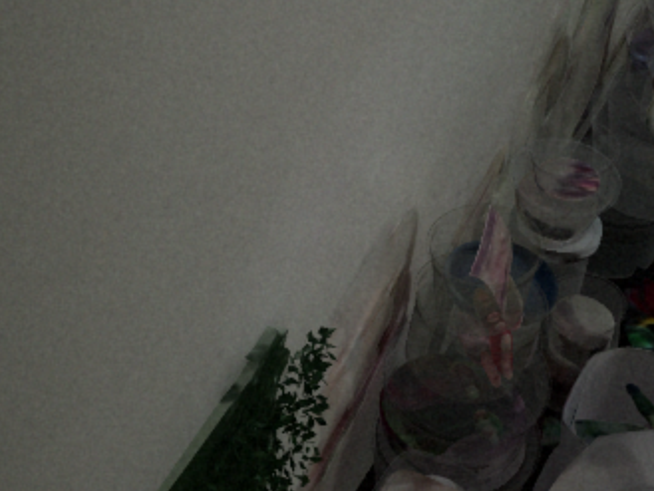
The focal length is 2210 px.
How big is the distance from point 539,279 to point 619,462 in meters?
0.223

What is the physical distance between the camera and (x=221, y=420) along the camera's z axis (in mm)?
1590

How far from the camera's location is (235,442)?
159.4 cm

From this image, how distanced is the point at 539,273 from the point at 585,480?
0.251 meters

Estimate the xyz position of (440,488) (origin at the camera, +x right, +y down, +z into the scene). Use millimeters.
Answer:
(97, 207, 1896)

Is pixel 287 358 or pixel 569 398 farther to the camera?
pixel 569 398

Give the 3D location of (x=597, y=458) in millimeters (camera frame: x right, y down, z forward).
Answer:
(237, 187, 1944)

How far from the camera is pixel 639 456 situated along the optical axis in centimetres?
195.3

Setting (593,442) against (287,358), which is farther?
(593,442)

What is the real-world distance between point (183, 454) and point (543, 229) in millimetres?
665

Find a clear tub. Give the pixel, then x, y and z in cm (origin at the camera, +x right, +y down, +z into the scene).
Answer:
[474, 368], at (12.6, 10.6, 190.1)

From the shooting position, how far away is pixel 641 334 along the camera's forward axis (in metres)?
2.176

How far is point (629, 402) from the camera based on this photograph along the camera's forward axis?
2.127 metres

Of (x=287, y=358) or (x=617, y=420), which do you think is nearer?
(x=287, y=358)

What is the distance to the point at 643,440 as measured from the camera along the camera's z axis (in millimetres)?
1972

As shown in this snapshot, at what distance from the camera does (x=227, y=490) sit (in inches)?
63.87

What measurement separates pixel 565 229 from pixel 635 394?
0.571ft

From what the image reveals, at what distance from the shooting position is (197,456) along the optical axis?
157.0 cm
